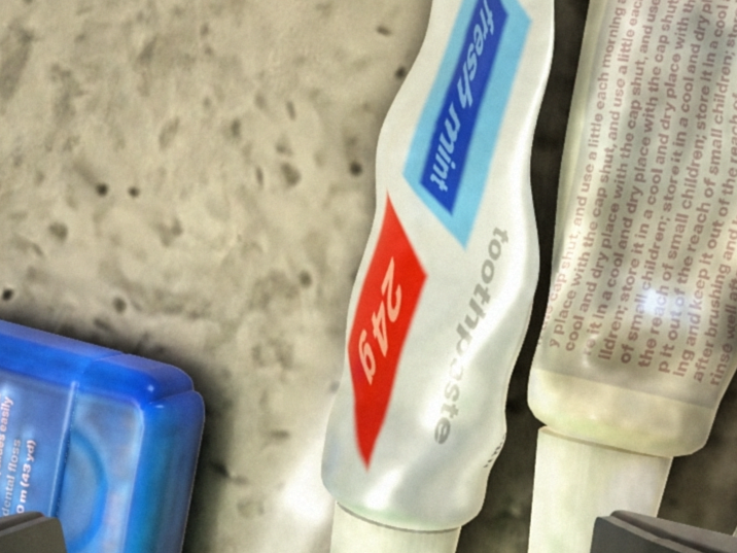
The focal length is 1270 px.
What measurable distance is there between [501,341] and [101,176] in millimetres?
79

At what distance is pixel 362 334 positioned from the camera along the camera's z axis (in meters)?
0.177

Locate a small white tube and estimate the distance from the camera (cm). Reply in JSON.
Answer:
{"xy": [645, 258], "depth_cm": 16.2}

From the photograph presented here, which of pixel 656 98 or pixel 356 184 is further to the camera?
pixel 356 184

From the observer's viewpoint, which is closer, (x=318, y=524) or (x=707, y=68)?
(x=707, y=68)

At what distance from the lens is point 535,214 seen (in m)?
0.184

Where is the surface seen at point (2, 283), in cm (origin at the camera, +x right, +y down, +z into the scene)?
(-6.2, 0.1, 21.4)

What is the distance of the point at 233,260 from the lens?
20.0 cm

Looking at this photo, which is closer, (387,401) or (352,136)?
(387,401)

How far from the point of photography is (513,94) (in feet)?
0.521

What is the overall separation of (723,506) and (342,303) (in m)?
0.062

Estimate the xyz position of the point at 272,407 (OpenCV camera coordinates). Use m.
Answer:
(-0.015, 0.020, 0.199)

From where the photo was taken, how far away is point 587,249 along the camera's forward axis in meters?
0.164

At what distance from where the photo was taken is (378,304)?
6.90 inches

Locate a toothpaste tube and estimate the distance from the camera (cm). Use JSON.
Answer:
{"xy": [453, 156], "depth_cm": 16.5}

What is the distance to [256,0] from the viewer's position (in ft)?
0.645

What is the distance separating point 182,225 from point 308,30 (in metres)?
0.037

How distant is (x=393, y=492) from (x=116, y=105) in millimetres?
81

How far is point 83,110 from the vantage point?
0.681 feet
